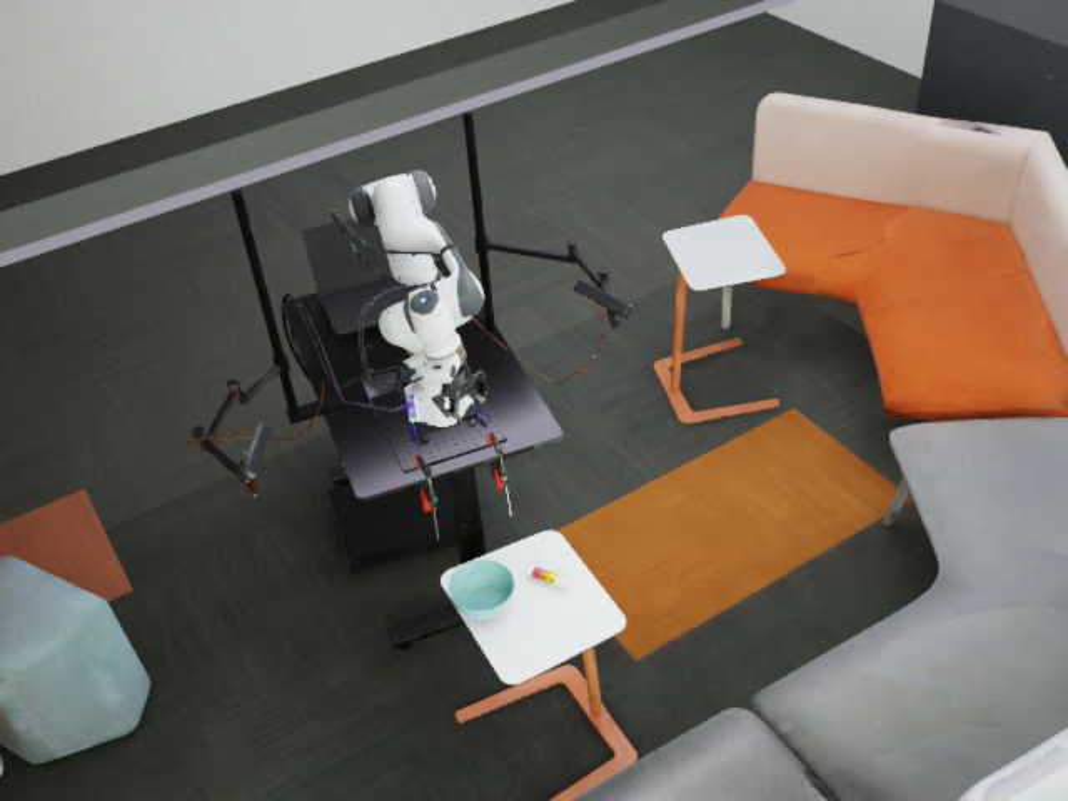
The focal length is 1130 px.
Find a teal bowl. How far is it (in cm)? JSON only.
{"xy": [478, 584], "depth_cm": 296.4}
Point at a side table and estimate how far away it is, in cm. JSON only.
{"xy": [740, 257], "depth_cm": 407.4}
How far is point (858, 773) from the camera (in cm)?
269.9
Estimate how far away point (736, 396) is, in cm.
445.6
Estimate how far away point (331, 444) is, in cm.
438.7
